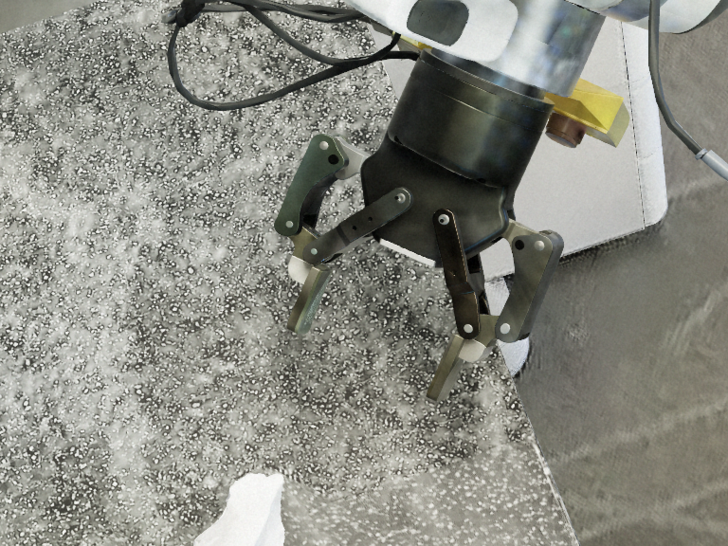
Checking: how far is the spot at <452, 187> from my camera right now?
5.6 feet.
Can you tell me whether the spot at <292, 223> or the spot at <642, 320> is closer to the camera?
The spot at <292, 223>, I think.
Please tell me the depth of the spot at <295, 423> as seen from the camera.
Maybe 6.0 feet.
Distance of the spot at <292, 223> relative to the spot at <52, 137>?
I get 0.9 feet.
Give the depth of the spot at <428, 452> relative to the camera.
Looks like 5.9 feet.
